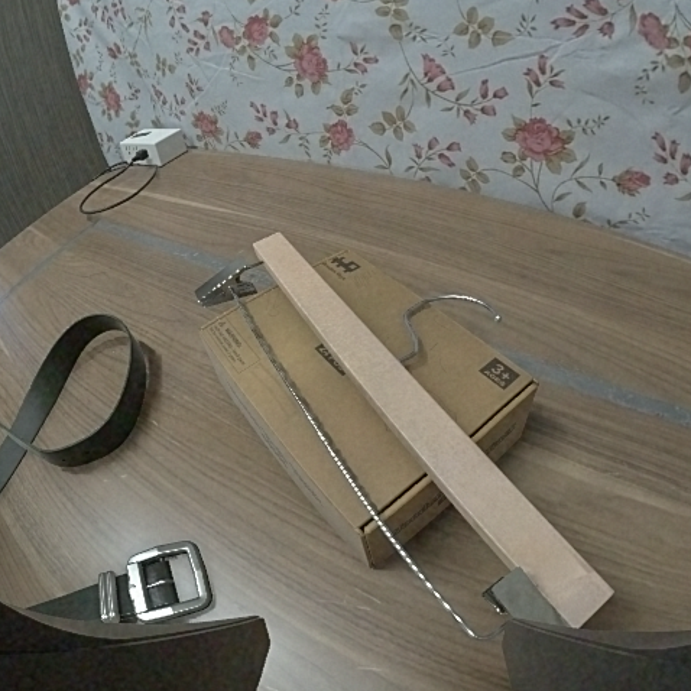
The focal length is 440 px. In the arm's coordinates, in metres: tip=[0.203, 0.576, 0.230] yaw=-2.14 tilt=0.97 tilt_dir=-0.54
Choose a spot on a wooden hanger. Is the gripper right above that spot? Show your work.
Wooden hanger: pixel (513, 535)
Spot straight below the gripper: (402, 655)
Gap right in the image ≈ 0.054 m
Gap up in the image ≈ 0.050 m
Image right, in the arm's axes = (cos(yaw), sin(yaw)) = (cos(-2.14), sin(-2.14)) = (-0.539, -0.842)
Image up, in the arm's axes = (-sin(yaw), cos(yaw)) = (0.842, -0.539)
Move = gap right · image right + gap up · image up = 0.054 · (-0.539, -0.842) + 0.050 · (0.842, -0.539) = (0.013, -0.072) m
New position = tip + move = (0.203, 0.576) + (0.013, -0.072) = (0.216, 0.504) m
Length of the move = √(0.013² + (-0.072)²) = 0.073 m
Lined up (within 0.02 m)? 0.073 ≥ 0.02, so no
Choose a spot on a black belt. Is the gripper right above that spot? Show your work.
Black belt: pixel (74, 454)
Spot straight below the gripper: (402, 655)
Gap right in the image ≈ -0.261 m
Gap up in the image ≈ 0.113 m
Image right, in the arm's axes = (cos(yaw), sin(yaw)) = (cos(-2.14), sin(-2.14)) = (-0.539, -0.842)
Image up, in the arm's axes = (-sin(yaw), cos(yaw)) = (0.842, -0.539)
Move = gap right · image right + gap up · image up = -0.261 · (-0.539, -0.842) + 0.113 · (0.842, -0.539) = (0.236, 0.159) m
New position = tip + move = (0.203, 0.576) + (0.236, 0.159) = (0.439, 0.735) m
Length of the move = √(0.236² + 0.159²) = 0.285 m
Lined up (within 0.02 m)? 0.285 ≥ 0.02, so no
